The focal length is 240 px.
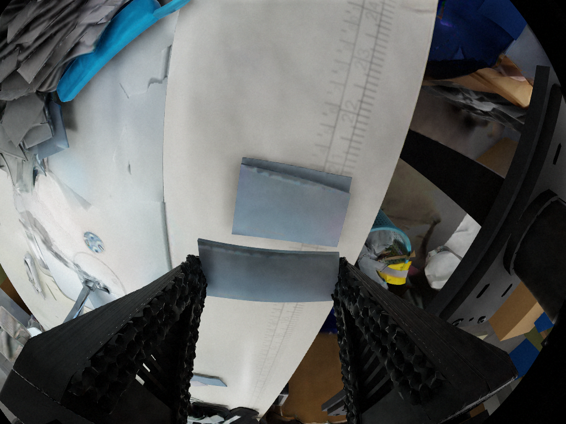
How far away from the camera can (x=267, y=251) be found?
87 mm

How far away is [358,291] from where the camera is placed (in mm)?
71

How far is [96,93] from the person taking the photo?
0.091 meters

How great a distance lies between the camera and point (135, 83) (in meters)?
0.091

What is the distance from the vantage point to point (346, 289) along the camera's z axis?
3.21 inches

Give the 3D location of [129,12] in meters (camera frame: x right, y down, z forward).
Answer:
(-0.069, -0.090, 0.064)

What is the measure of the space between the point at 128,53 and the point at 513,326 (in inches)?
72.37

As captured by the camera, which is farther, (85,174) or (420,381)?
(85,174)

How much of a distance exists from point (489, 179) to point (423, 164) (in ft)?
0.341

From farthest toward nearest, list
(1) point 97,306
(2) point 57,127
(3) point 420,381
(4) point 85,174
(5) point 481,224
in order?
1. (1) point 97,306
2. (5) point 481,224
3. (4) point 85,174
4. (2) point 57,127
5. (3) point 420,381

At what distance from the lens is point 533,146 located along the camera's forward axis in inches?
3.18

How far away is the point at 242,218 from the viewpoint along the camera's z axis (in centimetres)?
12.3

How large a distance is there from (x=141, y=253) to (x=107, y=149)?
0.075 metres

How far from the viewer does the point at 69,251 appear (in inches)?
5.98

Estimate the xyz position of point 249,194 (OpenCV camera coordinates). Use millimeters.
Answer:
(-17, -9, 116)

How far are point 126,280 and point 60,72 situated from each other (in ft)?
0.524

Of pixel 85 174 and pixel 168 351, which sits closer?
pixel 168 351

